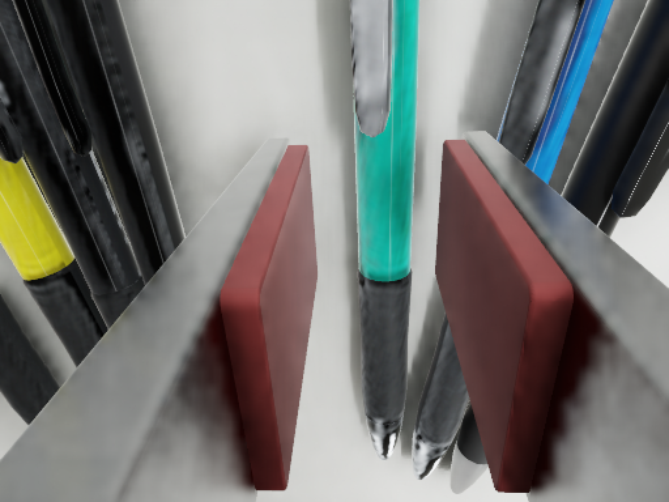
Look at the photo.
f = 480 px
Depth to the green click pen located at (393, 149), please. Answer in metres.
0.078 metres.
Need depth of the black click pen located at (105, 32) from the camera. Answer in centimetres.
7.4 centimetres.
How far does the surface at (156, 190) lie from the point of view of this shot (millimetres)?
86 millimetres.
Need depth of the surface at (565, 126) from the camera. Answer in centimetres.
7.6 centimetres.
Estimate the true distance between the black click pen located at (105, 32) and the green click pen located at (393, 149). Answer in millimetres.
49 millimetres.
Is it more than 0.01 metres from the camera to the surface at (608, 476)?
Yes.
